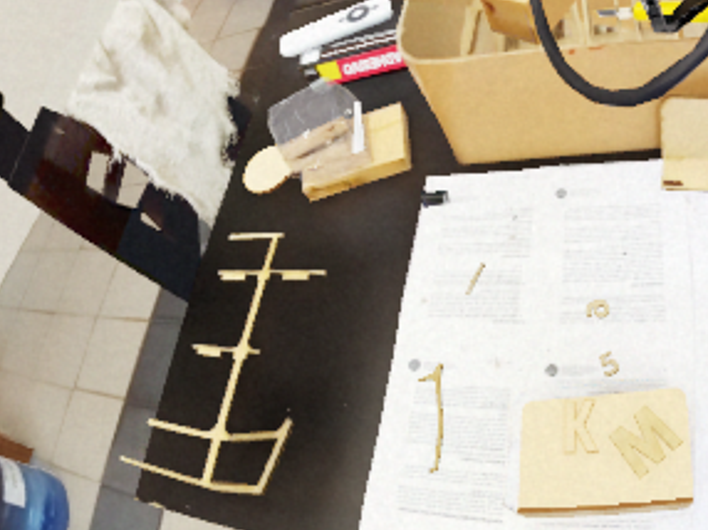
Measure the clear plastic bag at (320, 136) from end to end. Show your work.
Physical size ≈ 7.8 cm
Opposite edges: (305, 89), (333, 173)
Size in the image = √((333 − 305)² + (173 − 89)²) = 89 px
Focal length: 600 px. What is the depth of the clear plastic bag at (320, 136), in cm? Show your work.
Depth = focal length × physical size ÷ size in the image = 600 × 7.8 ÷ 89 = 52.6 cm
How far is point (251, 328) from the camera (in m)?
0.481
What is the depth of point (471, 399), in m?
0.380
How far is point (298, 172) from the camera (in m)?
0.497
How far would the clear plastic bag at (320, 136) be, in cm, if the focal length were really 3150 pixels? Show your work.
Depth = focal length × physical size ÷ size in the image = 3150 × 7.8 ÷ 89 = 276.1 cm
